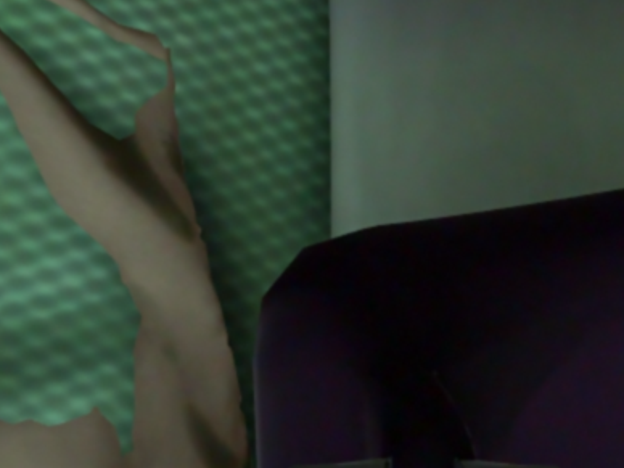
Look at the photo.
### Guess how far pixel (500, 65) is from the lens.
36.8 cm

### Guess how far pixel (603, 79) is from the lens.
38.5 cm

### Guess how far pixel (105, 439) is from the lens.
31.9 cm

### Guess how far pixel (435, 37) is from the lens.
35.9 cm

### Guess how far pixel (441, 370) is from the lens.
19.9 cm

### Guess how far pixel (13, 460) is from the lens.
30.4 cm

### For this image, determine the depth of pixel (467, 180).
36.2 cm

